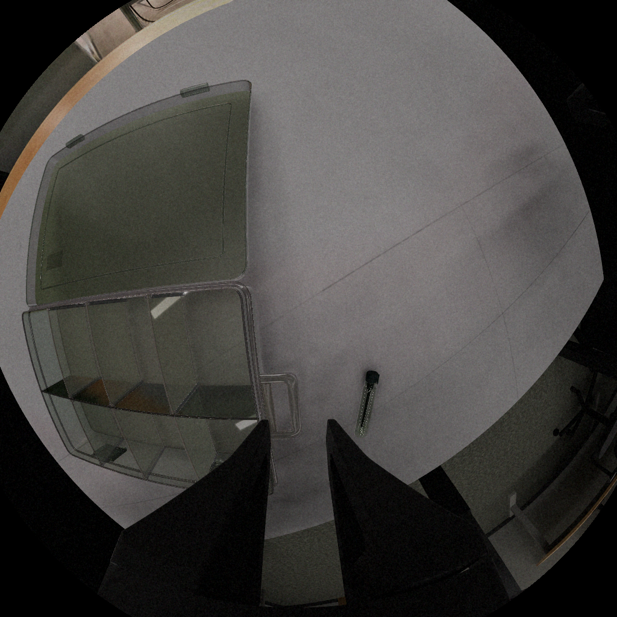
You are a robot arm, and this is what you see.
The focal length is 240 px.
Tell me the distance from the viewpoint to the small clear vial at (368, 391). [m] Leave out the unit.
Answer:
0.146
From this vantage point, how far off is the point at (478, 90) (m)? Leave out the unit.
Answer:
0.120
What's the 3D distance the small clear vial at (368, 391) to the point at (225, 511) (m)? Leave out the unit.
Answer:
0.123
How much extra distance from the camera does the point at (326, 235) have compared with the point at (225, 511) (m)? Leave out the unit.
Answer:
0.102
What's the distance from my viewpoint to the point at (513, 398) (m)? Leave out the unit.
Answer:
0.169
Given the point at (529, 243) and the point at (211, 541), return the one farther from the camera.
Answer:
point at (529, 243)
